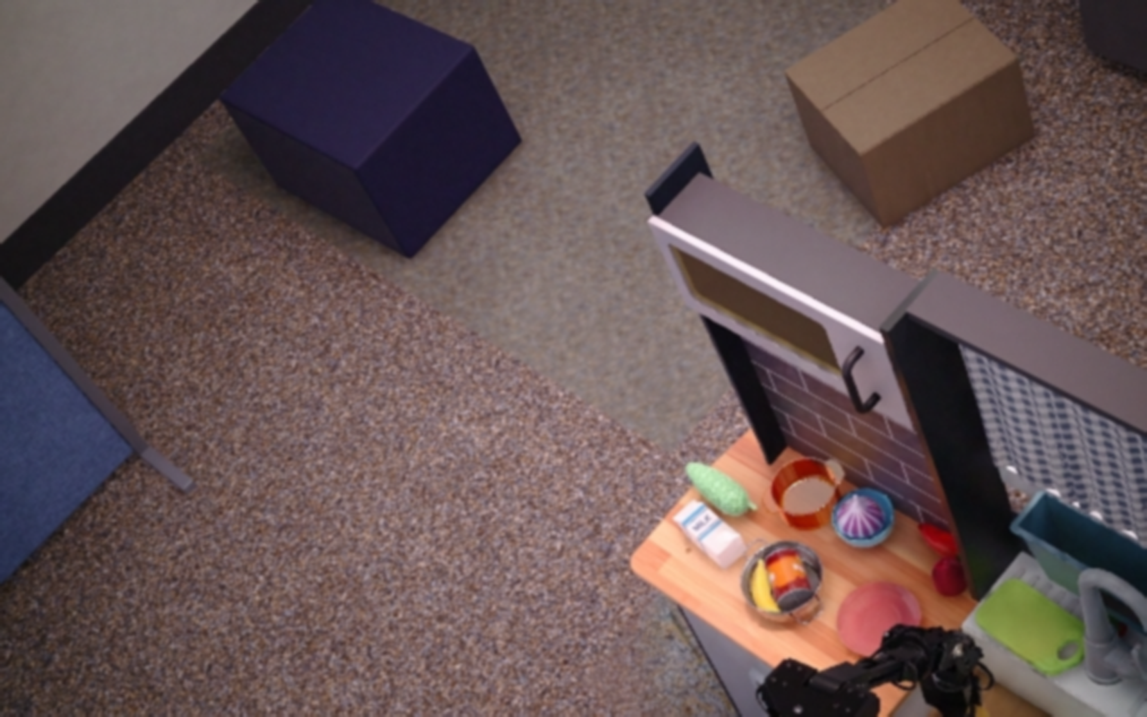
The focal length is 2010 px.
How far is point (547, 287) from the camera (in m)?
3.52
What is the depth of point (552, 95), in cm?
379.8
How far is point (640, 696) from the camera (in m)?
2.97
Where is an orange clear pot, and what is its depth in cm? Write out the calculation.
Location: (805, 504)
Edge pixels: (788, 525), (820, 461)
Apparent size = √((820 - 788)² + (525 - 461)²) = 72 px
Actual size ≈ 8.7 cm
Depth = focal length · actual size / apparent size = 2010 · 8.7 / 72 = 242.9 cm
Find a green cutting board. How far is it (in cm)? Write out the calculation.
Location: (1015, 624)
Edge pixels: (989, 598), (1082, 660)
Apparent size = √((1082 - 989)² + (660 - 598)²) = 112 px
Actual size ≈ 12.8 cm
Depth = focal length · actual size / apparent size = 2010 · 12.8 / 112 = 229.7 cm
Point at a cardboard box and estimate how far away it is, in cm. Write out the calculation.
Location: (902, 67)
Edge pixels: (821, 158), (1005, 44)
Apparent size = √((1005 - 821)² + (158 - 44)²) = 216 px
Actual size ≈ 36.8 cm
Depth = focal length · actual size / apparent size = 2010 · 36.8 / 216 = 342.4 cm
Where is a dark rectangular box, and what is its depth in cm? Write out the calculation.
Location: (400, 99)
Edge pixels: (285, 31), (465, 201)
Apparent size = √((465 - 285)² + (201 - 31)²) = 248 px
Actual size ≈ 46.9 cm
Depth = focal length · actual size / apparent size = 2010 · 46.9 / 248 = 380.1 cm
